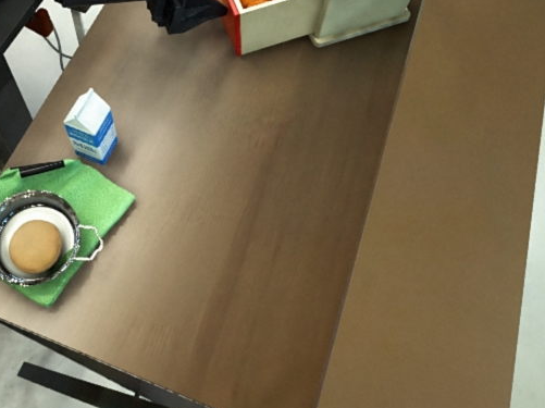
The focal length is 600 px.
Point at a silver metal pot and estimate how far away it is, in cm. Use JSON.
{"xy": [40, 202], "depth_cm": 66.5}
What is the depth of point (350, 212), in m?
0.699
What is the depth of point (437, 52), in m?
0.660
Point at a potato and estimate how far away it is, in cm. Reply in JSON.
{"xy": [35, 249], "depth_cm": 61.8}
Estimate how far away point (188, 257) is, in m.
0.665
